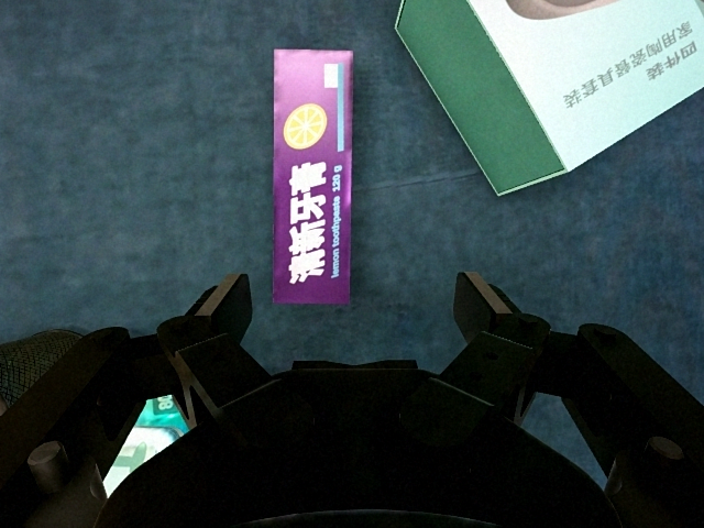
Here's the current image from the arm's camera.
The spot at (444,403) is at a depth of 0.064 metres.
The camera's distance to the purple toothpaste box at (298,174) comes out to 0.260 metres.
The scene depth at the spot at (308,120) is 0.259 metres.
The spot at (573,120) is more remote from the camera than the spot at (168,384) by 0.102 metres.
The spot at (120,475) has a depth from the camera of 0.252 metres.
Looking at the spot at (425,54) and the spot at (631,40), what sits nearer the lens is the spot at (631,40).
